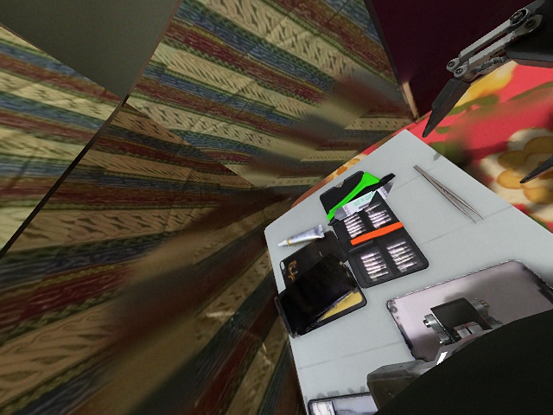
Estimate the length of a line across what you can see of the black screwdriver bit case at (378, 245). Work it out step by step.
Real size ~ 10.5 cm
Endpoints: (350, 266), (404, 227)
Apparent size = sqrt((404 - 350)**2 + (266 - 227)**2) = 67 px
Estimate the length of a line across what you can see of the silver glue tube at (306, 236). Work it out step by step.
Real size ~ 8.5 cm
Endpoints: (286, 244), (323, 230)
Apparent size = sqrt((323 - 286)**2 + (244 - 230)**2) = 40 px
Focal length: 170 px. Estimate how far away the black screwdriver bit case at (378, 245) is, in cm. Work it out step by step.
Distance = focal length * real size / apparent size = 170 * 10.5 / 67 = 26.6 cm
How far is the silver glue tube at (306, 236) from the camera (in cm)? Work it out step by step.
Distance = focal length * real size / apparent size = 170 * 8.5 / 40 = 36.1 cm
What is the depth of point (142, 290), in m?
0.20
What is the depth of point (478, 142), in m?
0.39
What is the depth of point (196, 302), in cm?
24.4
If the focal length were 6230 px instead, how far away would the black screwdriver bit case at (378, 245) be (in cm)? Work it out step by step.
Distance = focal length * real size / apparent size = 6230 * 10.5 / 67 = 976.3 cm
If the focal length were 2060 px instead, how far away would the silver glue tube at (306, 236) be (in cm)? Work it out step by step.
Distance = focal length * real size / apparent size = 2060 * 8.5 / 40 = 437.8 cm
